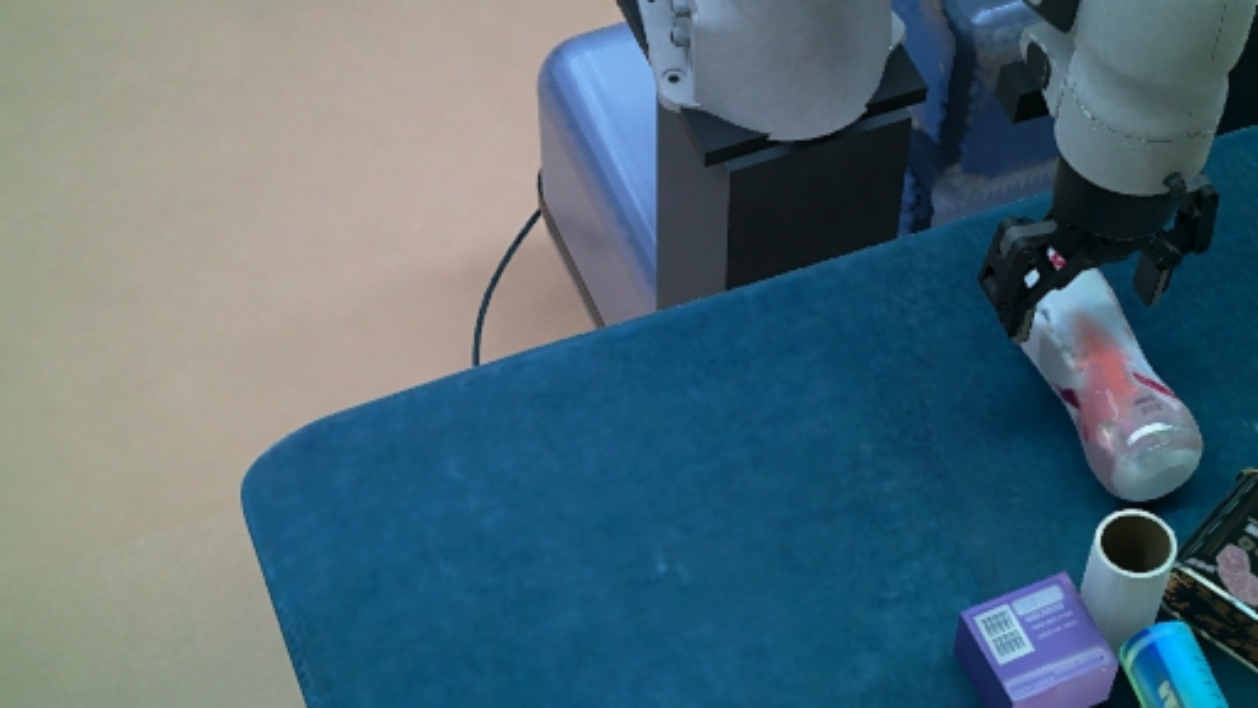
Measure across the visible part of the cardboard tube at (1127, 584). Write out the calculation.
True size ≈ 4.5 cm
Edges: (1086, 572), (1162, 595)
Apparent size = √((1162 - 1086)² + (595 - 572)²) = 79 px
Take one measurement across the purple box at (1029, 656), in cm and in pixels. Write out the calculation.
True size ≈ 8.3 cm
Edges: (970, 680), (1100, 629)
Apparent size = √((1100 - 970)² + (680 - 629)²) = 140 px
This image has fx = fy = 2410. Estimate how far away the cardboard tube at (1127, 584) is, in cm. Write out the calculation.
Distance = focal length × true size / apparent size = 2410 × 4.5 / 79 = 137.3 cm
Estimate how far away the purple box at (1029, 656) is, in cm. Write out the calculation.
Distance = focal length × true size / apparent size = 2410 × 8.3 / 140 = 142.9 cm
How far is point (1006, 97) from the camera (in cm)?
142.4
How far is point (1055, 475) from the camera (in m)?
1.523
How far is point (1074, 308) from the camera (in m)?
1.523
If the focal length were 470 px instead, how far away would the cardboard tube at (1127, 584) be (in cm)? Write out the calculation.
Distance = focal length × true size / apparent size = 470 × 4.5 / 79 = 26.8 cm
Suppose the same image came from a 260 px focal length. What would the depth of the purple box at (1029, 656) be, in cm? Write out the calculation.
Distance = focal length × true size / apparent size = 260 × 8.3 / 140 = 15.4 cm
